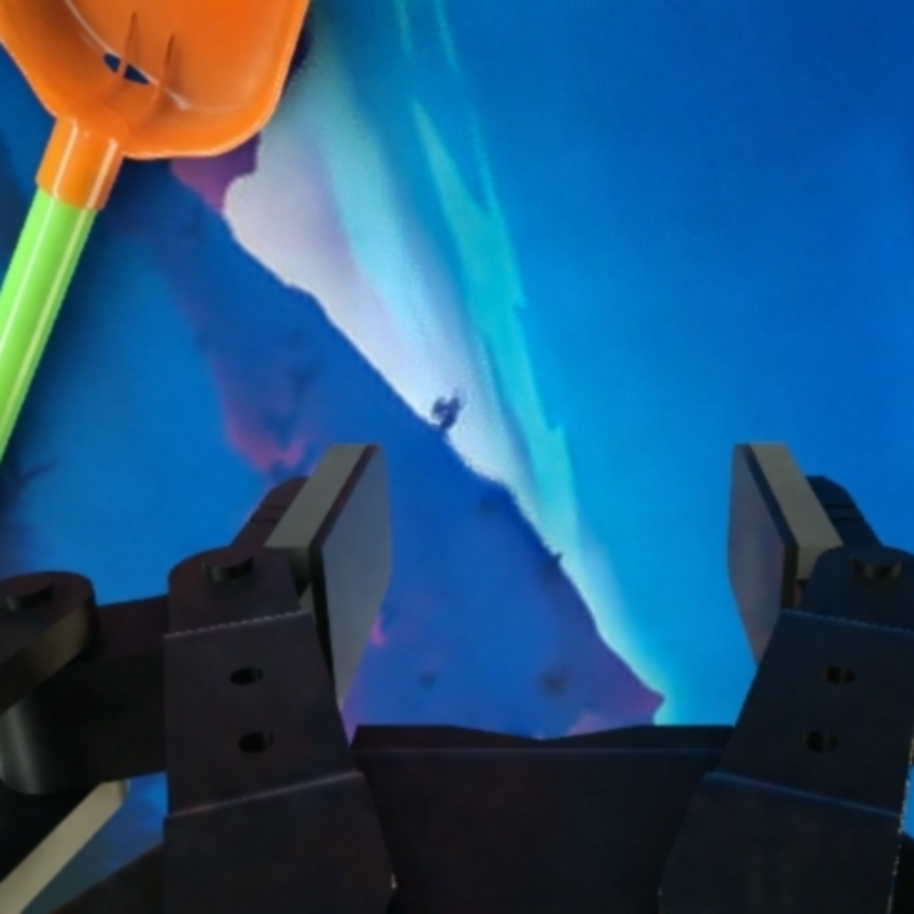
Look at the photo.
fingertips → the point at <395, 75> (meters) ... 0.27
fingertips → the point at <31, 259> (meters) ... 0.29
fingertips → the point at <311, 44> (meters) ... 0.27
